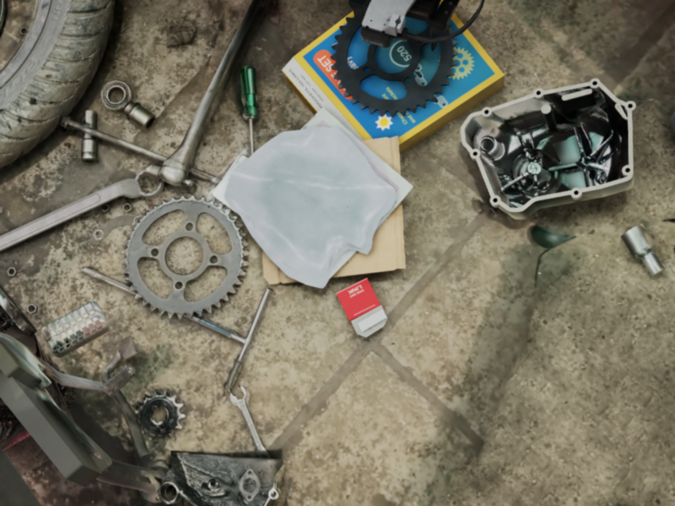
Work out how far the blue kit box seen at column 318, row 76 is from the camera's viewpoint.
Looks like 1.8 m.

What is the depth value of the white sheet seen at column 308, row 223?
Approximately 1.7 m.

Checking: how far is the silver socket seen at column 643, row 246 from my camera right now?
Somewhere near 1.7 m.

How far is the silver ring spanner seen at column 128, row 189 from where the picture was taken?
Estimated at 1.8 m.

How far back from the lens is the engine cover seen at column 579, row 145?
Around 1.7 m.

Depth to the black sprocket seen at column 352, row 80, please.
Maybe 1.8 m.

If I'm looking through this camera, how far away is pixel column 258, row 299?
Its depth is about 1.8 m.

